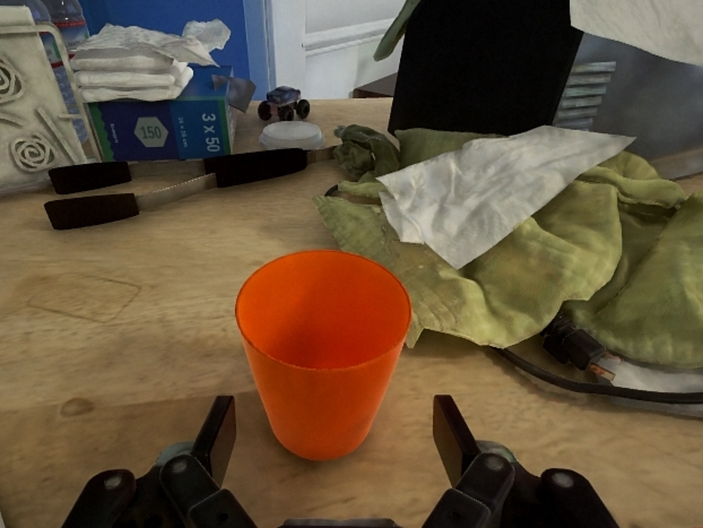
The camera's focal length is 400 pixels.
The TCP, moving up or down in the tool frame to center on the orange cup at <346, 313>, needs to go 24 millimeters up.
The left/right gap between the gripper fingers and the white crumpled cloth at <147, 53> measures 199 millimeters left.
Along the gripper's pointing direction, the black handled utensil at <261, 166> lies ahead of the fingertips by 292 millimeters.
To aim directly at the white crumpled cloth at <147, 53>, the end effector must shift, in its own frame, up.
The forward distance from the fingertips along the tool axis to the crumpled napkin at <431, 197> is 130 millimeters.
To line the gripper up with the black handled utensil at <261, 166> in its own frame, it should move 73 millimeters left and 96 millimeters up.
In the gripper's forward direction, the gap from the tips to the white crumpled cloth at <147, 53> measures 321 millimeters.
